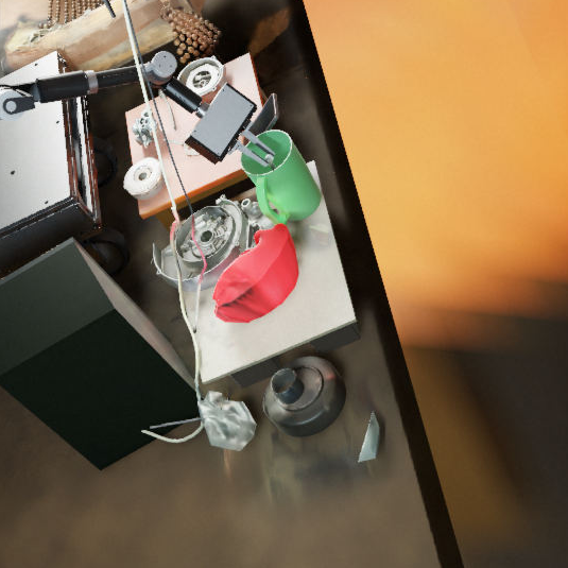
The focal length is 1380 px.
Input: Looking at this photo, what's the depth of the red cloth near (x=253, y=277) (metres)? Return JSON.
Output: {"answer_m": 2.90}
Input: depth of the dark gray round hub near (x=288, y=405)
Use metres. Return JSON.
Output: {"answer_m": 2.90}
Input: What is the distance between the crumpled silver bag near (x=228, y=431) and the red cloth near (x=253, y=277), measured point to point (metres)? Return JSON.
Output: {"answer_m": 0.33}
